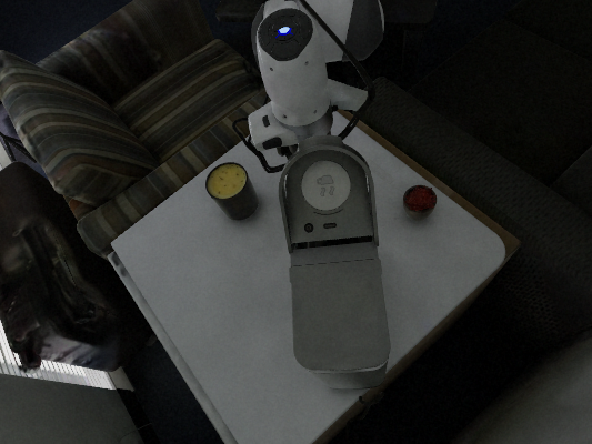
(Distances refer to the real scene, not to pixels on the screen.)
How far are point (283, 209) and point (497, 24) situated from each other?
4.058 ft

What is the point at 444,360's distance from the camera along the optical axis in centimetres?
132.7

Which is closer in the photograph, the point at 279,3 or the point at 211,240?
the point at 279,3

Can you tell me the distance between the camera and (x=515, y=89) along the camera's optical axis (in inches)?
47.17

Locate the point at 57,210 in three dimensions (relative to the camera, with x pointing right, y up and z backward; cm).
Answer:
(-81.4, 4.0, -137.0)

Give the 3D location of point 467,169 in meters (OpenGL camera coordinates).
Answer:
(0.377, 0.116, -0.912)

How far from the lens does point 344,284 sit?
1.602ft

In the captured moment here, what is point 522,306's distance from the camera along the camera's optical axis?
3.454ft

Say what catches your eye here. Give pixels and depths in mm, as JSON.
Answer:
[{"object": "dark candle jar", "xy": [227, 193], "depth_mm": 814}, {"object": "red succulent", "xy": [417, 198], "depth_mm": 772}, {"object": "gray coffee machine", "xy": [335, 308], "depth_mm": 478}]

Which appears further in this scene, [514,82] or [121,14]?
[121,14]

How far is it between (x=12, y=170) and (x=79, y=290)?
561 millimetres

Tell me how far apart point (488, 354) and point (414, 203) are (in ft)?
2.63

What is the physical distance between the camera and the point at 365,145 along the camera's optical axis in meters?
0.92

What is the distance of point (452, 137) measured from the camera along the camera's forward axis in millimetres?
955

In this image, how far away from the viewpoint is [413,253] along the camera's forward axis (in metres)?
0.80

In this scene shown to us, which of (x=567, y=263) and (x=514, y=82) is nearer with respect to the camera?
(x=567, y=263)

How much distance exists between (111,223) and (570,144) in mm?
1202

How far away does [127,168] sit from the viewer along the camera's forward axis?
107.4 centimetres
